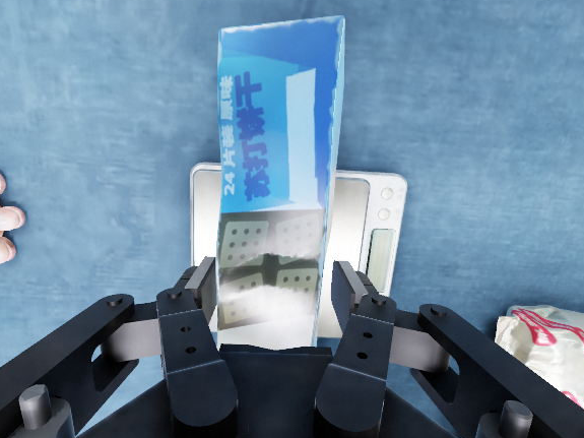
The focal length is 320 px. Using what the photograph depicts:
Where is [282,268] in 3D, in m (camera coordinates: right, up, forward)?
(-0.005, -0.021, 0.137)

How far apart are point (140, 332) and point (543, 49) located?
23.8cm

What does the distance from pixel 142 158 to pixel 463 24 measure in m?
0.190

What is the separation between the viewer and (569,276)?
0.214 meters

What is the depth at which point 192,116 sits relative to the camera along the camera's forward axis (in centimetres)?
17.6

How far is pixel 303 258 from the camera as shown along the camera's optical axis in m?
0.138

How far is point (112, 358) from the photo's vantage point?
0.330 feet

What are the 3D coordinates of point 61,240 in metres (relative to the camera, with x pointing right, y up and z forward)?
(-0.146, -0.013, 0.190)

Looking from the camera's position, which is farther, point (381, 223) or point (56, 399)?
point (381, 223)

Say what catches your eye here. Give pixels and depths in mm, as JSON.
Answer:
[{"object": "blue cookie package", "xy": [296, 103], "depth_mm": 119}]

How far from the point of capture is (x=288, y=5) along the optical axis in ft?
0.543

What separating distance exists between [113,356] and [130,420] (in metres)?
0.048

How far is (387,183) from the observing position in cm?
18.2

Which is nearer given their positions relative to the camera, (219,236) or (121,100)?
(219,236)

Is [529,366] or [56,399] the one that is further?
[529,366]

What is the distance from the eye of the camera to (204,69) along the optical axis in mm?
171

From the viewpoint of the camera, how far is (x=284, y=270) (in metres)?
0.137
